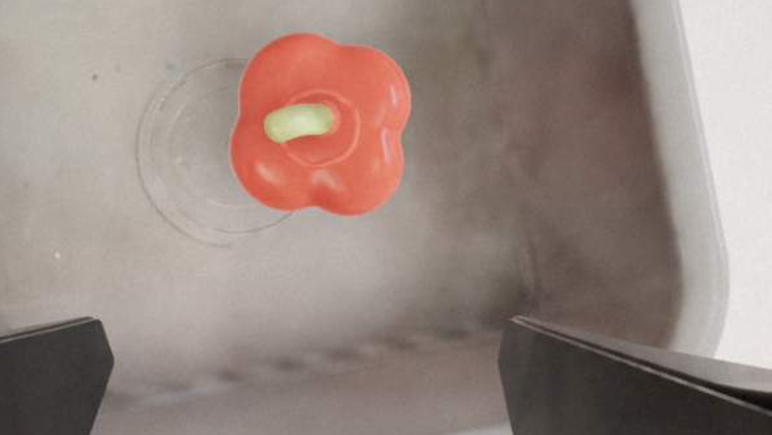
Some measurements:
How far do the fingertips need to slide left or right to match up with the red pepper at pixel (340, 126)?

right by 0.5 cm

Distance, please: fingertips to point (363, 379).
a. 6.6 cm b. 9.5 cm

b.

Looking at the image, how far left or right of the fingertips is point (678, 104)?
a. left by 8.2 cm b. right by 8.2 cm

b.

